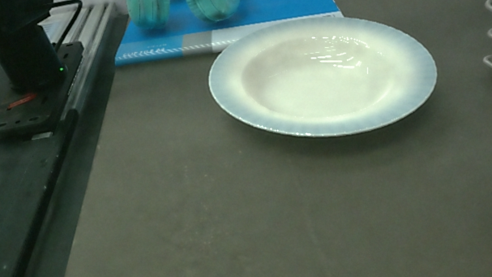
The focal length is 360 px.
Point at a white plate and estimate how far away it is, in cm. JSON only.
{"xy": [271, 93], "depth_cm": 38.3}
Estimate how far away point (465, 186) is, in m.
0.272
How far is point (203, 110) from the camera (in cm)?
39.3
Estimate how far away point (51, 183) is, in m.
0.341
